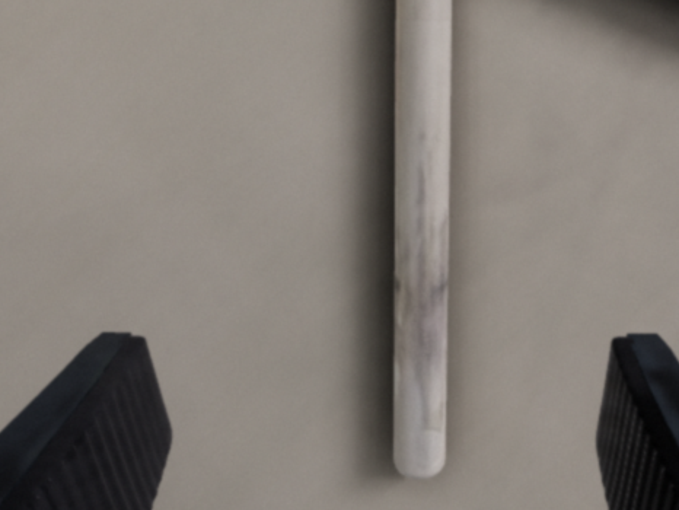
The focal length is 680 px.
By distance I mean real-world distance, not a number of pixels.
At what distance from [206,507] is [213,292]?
0.065 m

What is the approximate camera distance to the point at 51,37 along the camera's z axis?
0.604 feet

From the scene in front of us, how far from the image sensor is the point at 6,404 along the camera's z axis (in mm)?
217

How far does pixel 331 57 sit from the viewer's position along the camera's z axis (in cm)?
17.5

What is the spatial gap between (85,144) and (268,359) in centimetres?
7.7

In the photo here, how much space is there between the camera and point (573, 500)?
0.665ft

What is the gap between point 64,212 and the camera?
0.198 metres

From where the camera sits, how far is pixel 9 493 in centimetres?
7.8

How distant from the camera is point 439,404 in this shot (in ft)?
0.612

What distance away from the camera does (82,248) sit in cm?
20.0

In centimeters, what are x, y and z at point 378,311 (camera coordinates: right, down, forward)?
(1.2, 1.4, 19.4)

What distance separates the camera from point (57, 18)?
18.2 centimetres

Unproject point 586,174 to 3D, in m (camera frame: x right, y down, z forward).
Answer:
(0.067, -0.022, 0.174)

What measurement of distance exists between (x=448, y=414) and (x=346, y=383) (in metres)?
0.030

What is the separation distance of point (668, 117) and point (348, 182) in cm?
8.8

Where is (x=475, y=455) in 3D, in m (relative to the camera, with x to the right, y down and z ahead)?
(0.040, 0.056, 0.203)

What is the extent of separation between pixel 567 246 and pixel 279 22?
0.099m
